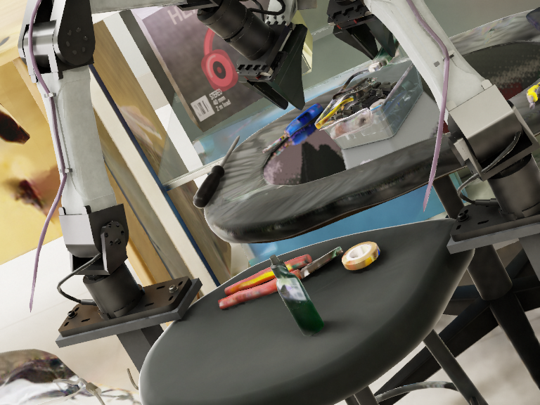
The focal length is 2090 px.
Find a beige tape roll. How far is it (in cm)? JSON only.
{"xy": [361, 253], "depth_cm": 272.0}
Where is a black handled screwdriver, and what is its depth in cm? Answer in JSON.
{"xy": [202, 198], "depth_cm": 300.0}
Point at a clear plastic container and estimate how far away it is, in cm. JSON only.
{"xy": [357, 124], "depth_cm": 287.4}
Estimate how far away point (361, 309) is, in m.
2.596
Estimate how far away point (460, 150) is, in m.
2.512
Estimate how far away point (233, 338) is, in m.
2.692
